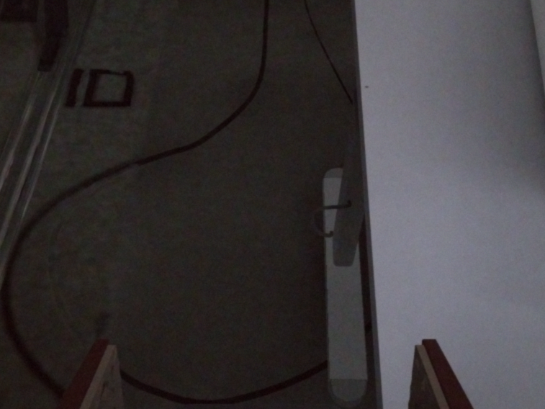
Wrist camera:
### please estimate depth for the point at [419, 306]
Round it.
about 36 centimeters

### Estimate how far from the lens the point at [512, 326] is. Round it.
about 36 centimeters

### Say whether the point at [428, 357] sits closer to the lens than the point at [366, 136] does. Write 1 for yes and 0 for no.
1

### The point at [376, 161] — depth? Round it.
about 43 centimeters

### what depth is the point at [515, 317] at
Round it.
about 36 centimeters

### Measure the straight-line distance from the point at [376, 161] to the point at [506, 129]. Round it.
about 10 centimeters

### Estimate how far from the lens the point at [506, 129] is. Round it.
about 44 centimeters

